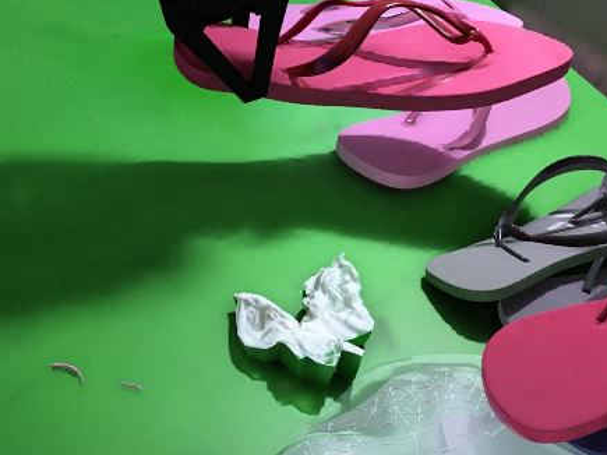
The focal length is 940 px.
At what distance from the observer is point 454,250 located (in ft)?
1.887

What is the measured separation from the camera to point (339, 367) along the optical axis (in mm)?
475

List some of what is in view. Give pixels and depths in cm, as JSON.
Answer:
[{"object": "crumpled white tissue", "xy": [330, 344], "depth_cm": 46.8}, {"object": "pink flip flop", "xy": [377, 69], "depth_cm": 58.0}]

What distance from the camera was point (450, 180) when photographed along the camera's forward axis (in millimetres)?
640

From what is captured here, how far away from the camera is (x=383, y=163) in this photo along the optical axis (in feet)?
2.045

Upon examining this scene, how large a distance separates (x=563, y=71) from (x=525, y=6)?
0.318m

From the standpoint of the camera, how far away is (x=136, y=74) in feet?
2.339

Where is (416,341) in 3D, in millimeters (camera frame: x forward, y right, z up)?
(505, 60, -61)

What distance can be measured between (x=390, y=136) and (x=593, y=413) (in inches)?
11.21

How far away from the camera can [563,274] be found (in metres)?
0.568

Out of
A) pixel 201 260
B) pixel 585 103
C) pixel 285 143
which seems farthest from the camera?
pixel 585 103

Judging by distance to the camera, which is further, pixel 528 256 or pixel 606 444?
pixel 528 256

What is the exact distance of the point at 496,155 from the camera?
26.55 inches

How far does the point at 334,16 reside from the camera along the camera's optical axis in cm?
80.9

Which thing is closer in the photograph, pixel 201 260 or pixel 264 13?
pixel 264 13

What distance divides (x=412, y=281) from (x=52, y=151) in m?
0.251

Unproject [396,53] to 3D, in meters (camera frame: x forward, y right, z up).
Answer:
(0.595, 0.059, 0.110)

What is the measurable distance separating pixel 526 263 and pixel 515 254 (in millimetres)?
11
